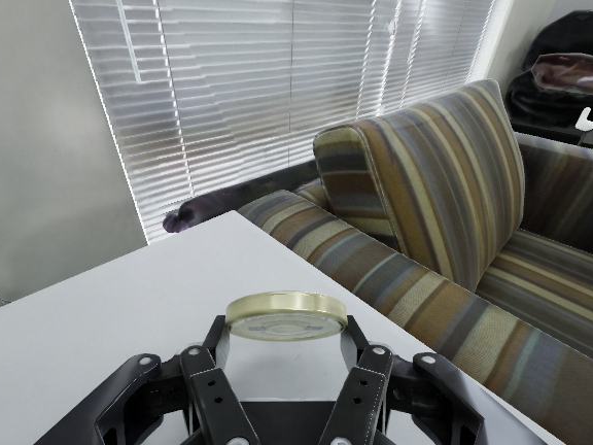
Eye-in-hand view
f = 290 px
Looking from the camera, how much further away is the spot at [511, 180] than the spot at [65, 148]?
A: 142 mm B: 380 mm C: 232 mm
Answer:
A
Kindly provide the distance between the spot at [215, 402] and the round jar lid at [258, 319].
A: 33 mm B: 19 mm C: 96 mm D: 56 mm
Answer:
D
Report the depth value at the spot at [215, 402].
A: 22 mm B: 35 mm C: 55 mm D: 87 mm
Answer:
D
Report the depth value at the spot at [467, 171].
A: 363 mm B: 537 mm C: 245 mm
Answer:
B
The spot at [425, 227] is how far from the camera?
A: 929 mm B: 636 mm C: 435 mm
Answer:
C
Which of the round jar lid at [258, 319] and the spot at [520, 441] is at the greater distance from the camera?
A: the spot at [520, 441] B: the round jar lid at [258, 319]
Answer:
B
